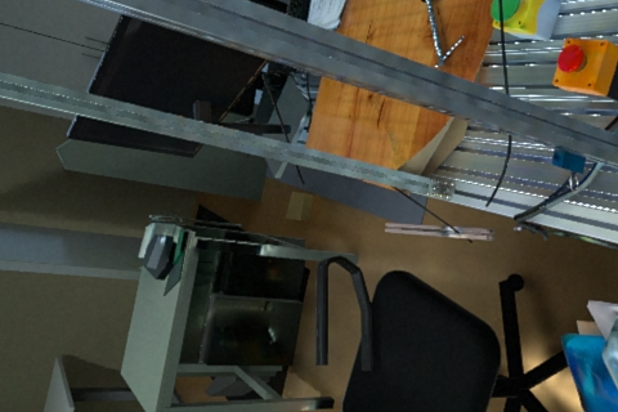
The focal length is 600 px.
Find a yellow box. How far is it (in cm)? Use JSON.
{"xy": [532, 8], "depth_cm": 94.3}
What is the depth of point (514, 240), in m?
1.914
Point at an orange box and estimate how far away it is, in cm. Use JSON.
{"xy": [604, 74], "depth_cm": 81.6}
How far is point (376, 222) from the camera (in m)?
2.554
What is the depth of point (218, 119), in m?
1.644
